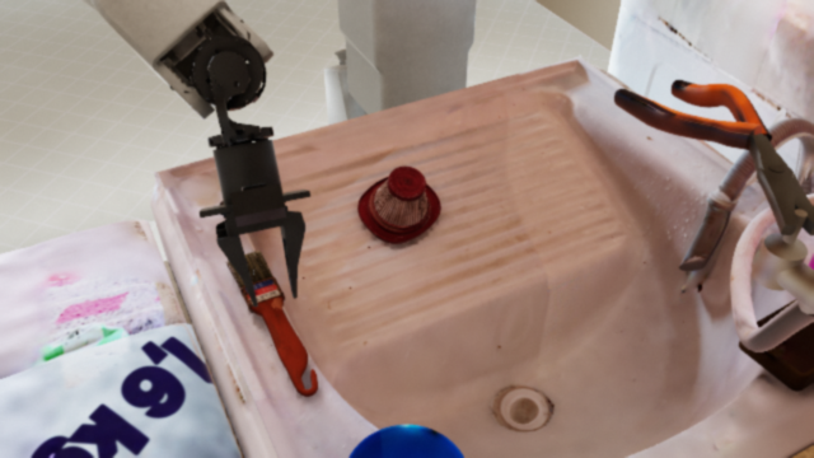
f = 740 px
Tell me if the round sink drain located at (519, 405) would slide into a 4.7 cm opening without touching the sides. Write 1 for yes and 0 for no.
0
Which would the camera see as farther away: the pale pink hose located at (784, 325) or the paintbrush? Reply in plain English.
Comparing the paintbrush and the pale pink hose located at (784, 325), the more distant object is the paintbrush.
The grey ribbed drain hose located at (715, 224) — depth? Reply in plain English.
Relative to the camera, the grey ribbed drain hose located at (715, 224) sits at a depth of 87.0 cm.
Could you estimate how far the red cone filter is from the camera? Reply in plain English.
The z-distance from the camera to the red cone filter is 91.0 cm.
